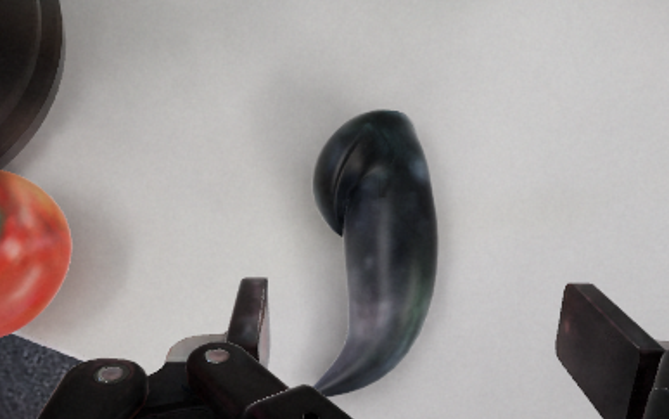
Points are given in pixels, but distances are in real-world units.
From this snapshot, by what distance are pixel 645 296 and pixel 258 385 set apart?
0.916 ft

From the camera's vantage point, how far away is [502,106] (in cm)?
32.7

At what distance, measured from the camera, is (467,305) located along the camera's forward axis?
0.293 meters

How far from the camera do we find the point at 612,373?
5.33 inches

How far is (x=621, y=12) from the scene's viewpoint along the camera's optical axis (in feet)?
1.201

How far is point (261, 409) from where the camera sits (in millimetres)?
91

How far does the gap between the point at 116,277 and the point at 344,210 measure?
100mm

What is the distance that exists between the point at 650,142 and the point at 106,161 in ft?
0.944

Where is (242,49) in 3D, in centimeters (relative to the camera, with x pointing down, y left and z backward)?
(-7.7, 4.4, -29.5)

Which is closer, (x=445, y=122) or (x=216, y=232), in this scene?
(x=216, y=232)

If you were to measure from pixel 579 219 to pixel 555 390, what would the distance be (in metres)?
0.089

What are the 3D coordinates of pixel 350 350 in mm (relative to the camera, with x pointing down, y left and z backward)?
(59, -6, -256)

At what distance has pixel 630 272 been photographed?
0.323 metres

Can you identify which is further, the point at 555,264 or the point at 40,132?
the point at 555,264

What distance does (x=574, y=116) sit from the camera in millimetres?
338

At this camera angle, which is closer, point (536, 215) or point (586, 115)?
point (536, 215)

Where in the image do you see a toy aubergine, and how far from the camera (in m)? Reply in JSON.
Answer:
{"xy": [374, 187], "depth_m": 0.252}

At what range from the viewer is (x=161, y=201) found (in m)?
0.266
